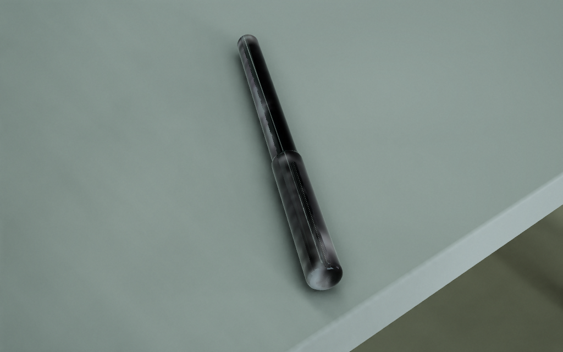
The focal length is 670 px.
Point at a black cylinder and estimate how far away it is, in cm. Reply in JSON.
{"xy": [293, 172], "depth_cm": 25.2}
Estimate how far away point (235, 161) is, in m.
0.278
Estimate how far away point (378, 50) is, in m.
0.352
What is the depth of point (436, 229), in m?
0.253
